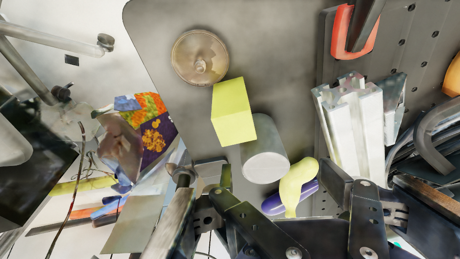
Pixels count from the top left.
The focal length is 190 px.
Move the jaws to point at the yellow block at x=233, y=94: how far each way? Report lengths in mm. Answer in JSON. Positive means left and down.
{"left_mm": 34, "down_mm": -60}
Compute the distance along the gripper's forward axis from the finger tips to the yellow block. Report lengths in mm. Answer in JSON.
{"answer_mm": 11}
fingertips to the yellow banana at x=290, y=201, forward component along the tool axis only? Report lengths in mm. Answer in JSON.
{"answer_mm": 67}
how far from point x=405, y=38 are the gripper tips right now
Report lengths in mm. Answer in JSON.
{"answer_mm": 151}
